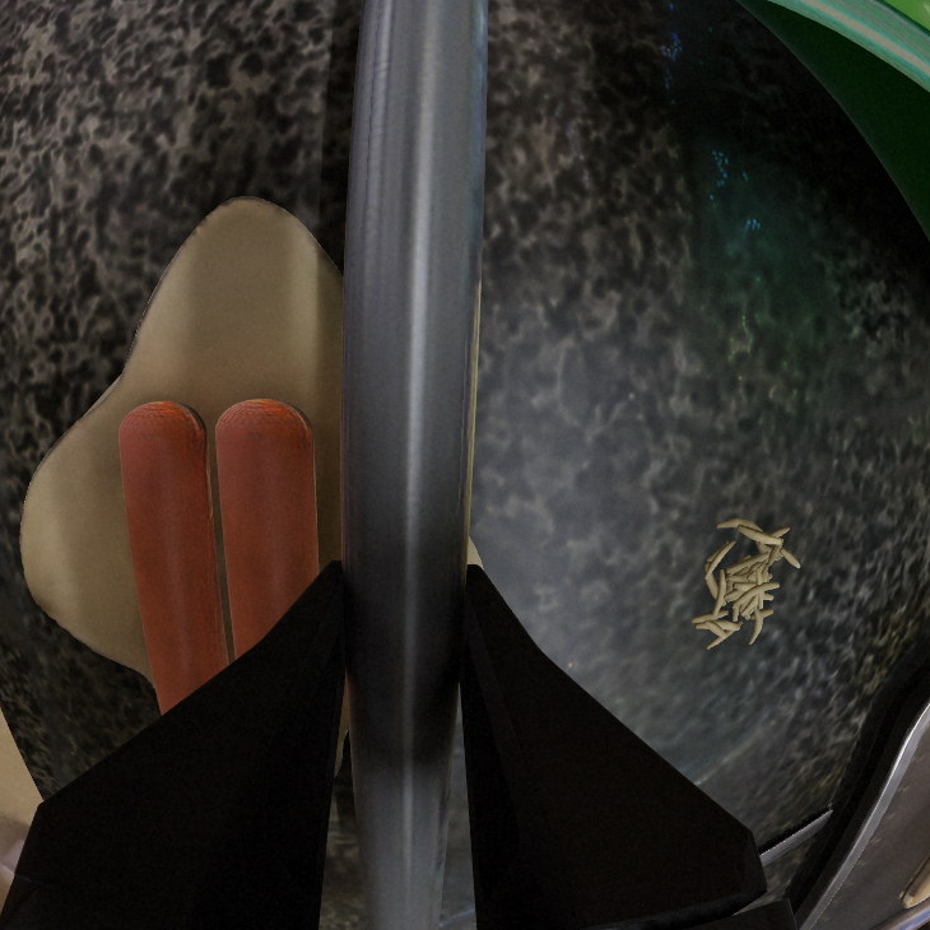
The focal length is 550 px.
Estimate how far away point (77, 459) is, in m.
0.14
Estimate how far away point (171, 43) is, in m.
0.12
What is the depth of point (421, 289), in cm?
8.0
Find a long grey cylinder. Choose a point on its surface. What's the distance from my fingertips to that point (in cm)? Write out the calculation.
Where the fingertips would meet: at (404, 584), depth ~ 10.9 cm
Long grey cylinder: at (438, 278), depth ~ 8.1 cm
Ahead = object depth - fingertip depth = 8.1 - 10.9 = -2.8 cm
Right of the fingertips ~ 0.7 cm
Down from the fingertips ~ -5.4 cm
Distance = sqrt(ahead**2 + right**2 + down**2) = sqrt((-2.8)**2 + 0.7**2 + (-5.4)**2) = 6.1 cm
